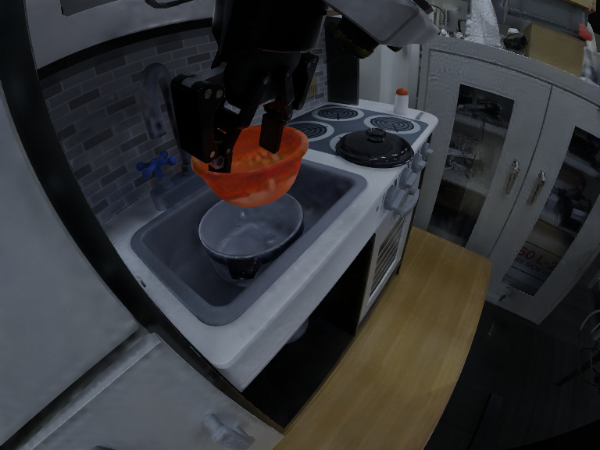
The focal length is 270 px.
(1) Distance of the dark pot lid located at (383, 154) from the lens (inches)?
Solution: 13.5 inches.
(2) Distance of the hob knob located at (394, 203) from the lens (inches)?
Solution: 15.0 inches.
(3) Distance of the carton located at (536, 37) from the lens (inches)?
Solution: 16.9 inches.
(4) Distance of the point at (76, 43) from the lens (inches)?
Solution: 4.7 inches.
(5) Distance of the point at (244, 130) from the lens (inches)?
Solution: 10.5 inches.
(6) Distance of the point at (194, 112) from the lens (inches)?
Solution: 5.4 inches.
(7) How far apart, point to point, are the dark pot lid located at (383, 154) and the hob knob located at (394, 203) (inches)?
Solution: 3.1 inches.
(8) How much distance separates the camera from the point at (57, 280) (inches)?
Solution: 2.5 inches.
